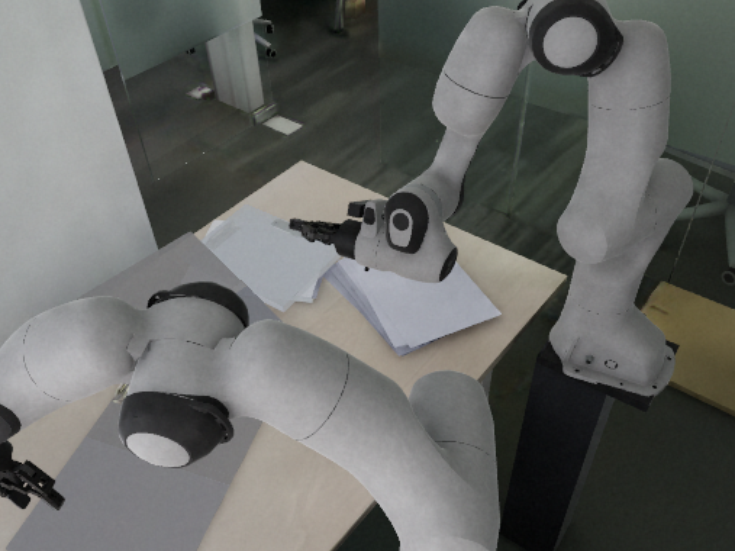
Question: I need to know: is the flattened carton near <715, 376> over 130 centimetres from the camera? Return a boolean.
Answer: True

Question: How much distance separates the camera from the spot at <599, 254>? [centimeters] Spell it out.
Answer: One hundred ten centimetres.

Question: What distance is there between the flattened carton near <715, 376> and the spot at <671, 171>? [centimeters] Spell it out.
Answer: One hundred thirty-three centimetres.

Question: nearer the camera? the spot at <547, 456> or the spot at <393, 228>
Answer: The spot at <393, 228>.

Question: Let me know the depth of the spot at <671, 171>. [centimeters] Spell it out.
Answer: One hundred fifteen centimetres.

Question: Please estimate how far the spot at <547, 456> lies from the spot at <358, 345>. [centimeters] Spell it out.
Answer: Fifty-one centimetres.

